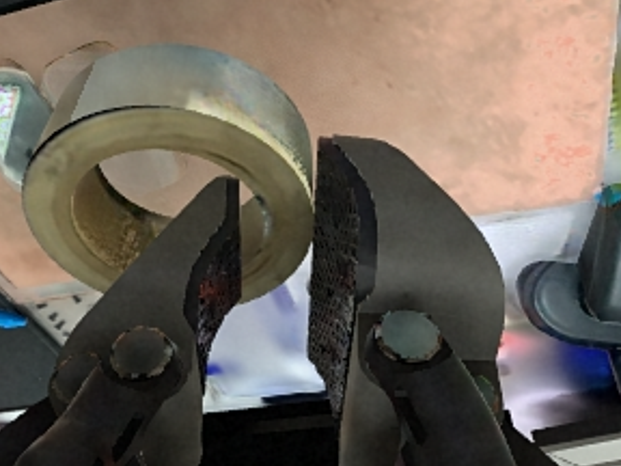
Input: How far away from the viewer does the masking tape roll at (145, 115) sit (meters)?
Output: 0.104 m
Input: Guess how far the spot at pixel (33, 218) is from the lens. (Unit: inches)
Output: 4.8 in
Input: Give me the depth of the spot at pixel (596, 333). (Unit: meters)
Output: 0.326 m
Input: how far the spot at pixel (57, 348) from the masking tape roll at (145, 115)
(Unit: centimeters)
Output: 31.2 cm
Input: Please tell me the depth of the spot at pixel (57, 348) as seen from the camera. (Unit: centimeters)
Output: 37.6 cm
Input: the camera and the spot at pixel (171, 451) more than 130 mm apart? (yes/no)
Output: no
